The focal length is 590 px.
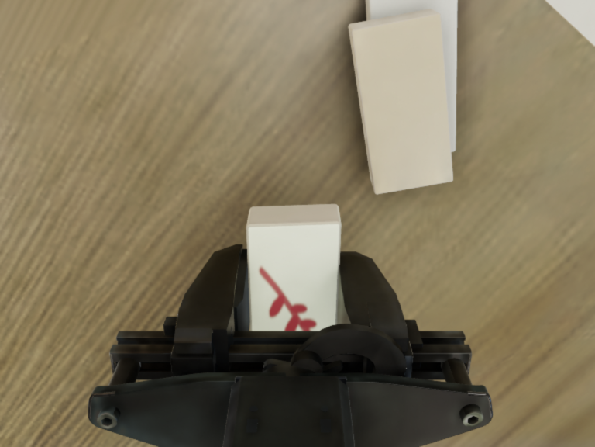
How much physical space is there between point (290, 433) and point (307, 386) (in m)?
0.015

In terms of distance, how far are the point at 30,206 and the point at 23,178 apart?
1.3 centimetres

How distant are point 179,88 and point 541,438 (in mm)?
254

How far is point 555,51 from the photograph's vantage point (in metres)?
0.227

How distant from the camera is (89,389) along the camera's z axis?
11.77 inches

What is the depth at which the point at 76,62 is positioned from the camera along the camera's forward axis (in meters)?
0.228

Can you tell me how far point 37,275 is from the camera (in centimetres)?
27.0

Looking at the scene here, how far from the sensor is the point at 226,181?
25.0 cm

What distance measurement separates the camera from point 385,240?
0.262m

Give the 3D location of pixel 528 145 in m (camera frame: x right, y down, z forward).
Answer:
(0.095, -0.032, 0.243)

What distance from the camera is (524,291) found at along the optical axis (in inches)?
10.76

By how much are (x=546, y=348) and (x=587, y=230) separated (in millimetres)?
64

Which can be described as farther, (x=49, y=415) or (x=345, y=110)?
(x=49, y=415)

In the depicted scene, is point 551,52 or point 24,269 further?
point 24,269

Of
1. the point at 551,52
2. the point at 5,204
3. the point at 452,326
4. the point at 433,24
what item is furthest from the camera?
the point at 452,326

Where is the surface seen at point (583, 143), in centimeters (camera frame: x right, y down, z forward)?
(11.7, -3.3, 24.2)

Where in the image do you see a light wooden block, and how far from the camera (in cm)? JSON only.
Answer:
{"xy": [418, 146], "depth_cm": 21.2}

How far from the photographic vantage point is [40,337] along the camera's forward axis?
0.285 meters
